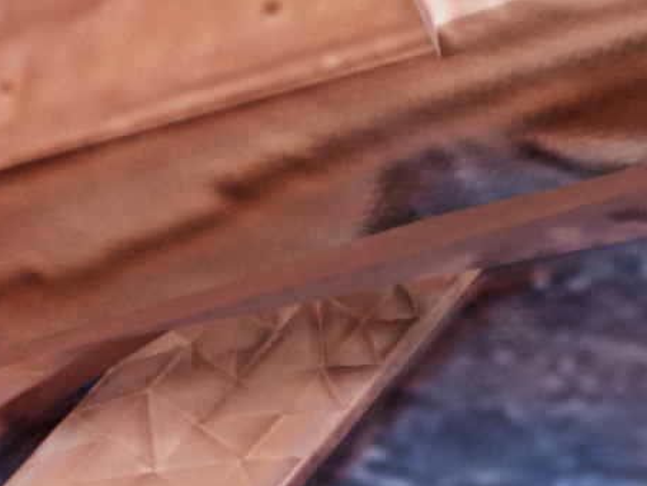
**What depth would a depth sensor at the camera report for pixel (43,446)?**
37.3 inches.

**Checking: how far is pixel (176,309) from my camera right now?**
36.5 inches.

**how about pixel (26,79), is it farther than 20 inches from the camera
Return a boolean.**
True

